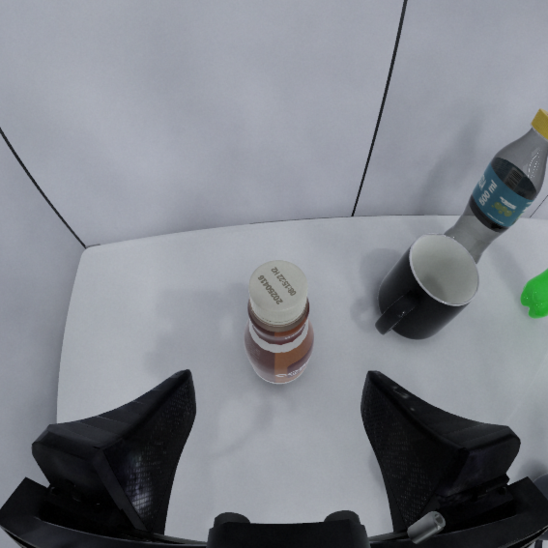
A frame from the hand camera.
Q1. Measured from the camera, is the brown coffee bottle @ x=274, y=360 farther than the black mug @ x=409, y=297?
1. No 2. Yes
A1. 1

Q2. Depth-wise, which is further back, pixel x=201, y=513 or the gray drink bottle @ x=489, y=220?
1. pixel x=201, y=513 2. the gray drink bottle @ x=489, y=220
A2. 2

Q3. camera to pixel x=52, y=122 distance pls
1. 19.7cm 2. 13.2cm
A3. 1

Q4. Depth to pixel x=207, y=522, please.
1. 12.2cm 2. 53.3cm 3. 20.0cm 4. 32.6cm
A4. 3

Q5. I want to know how far pixel x=198, y=367 is from the camera.
1. 58.8cm 2. 121.3cm 3. 28.5cm
A5. 3

Q6. What depth would a depth sensor at the camera report for pixel x=478, y=385?
1. 44.6cm 2. 25.9cm
A6. 2

